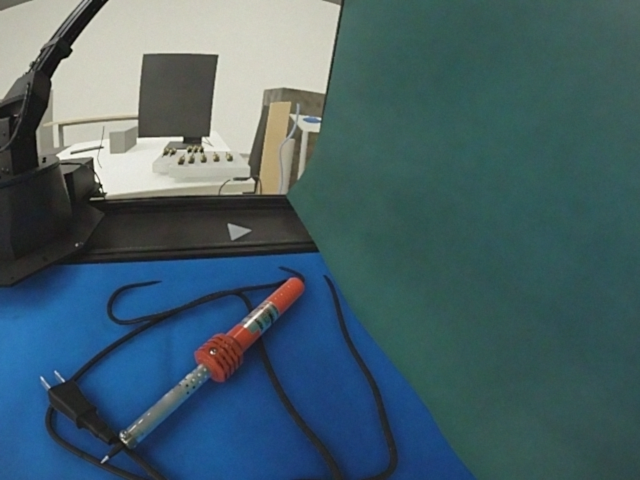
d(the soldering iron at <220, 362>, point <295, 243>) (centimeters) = 18
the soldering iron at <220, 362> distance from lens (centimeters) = 15
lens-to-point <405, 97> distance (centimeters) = 24
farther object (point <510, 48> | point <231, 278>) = point <231, 278>
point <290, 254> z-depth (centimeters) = 29
